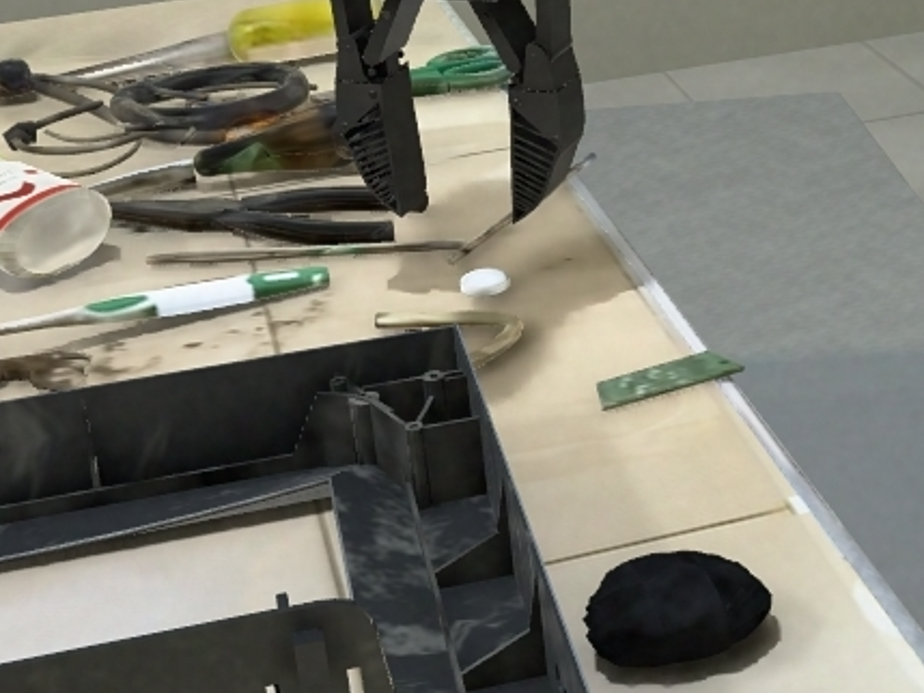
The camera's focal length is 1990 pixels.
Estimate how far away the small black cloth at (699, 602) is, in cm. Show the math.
True size ≈ 5.9 cm
Edges: (583, 621), (768, 591)
Size in the image = √((768 − 583)² + (621 − 591)²) = 187 px
Distance = focal length × true size ÷ size in the image = 1990 × 5.9 ÷ 187 = 62.8 cm
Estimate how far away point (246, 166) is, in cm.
101.1
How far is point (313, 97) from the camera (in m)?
1.13
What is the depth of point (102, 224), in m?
0.93
